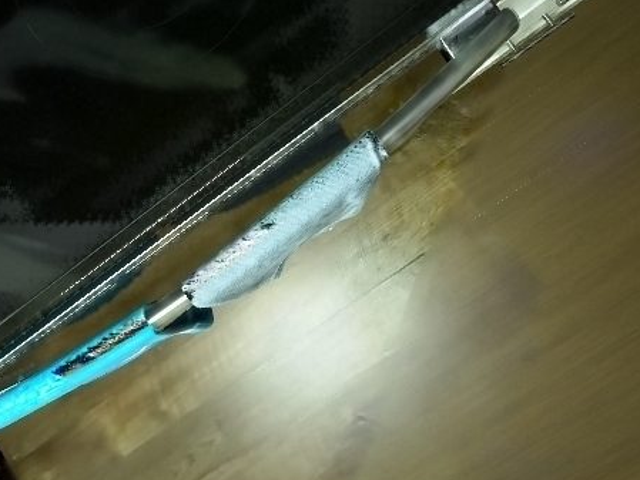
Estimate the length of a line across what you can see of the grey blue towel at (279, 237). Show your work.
Actual size ≈ 21.9 cm
Endpoints: (196, 306), (386, 151)
Apparent size = √((386 - 196)² + (306 - 151)²) = 245 px
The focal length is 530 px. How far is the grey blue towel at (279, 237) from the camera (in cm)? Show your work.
Depth = focal length · actual size / apparent size = 530 · 21.9 / 245 = 47.4 cm
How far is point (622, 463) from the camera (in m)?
1.183
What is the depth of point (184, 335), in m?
1.378
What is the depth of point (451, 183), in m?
1.252
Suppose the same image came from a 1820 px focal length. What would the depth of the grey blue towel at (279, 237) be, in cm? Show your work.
Depth = focal length · actual size / apparent size = 1820 · 21.9 / 245 = 162.7 cm
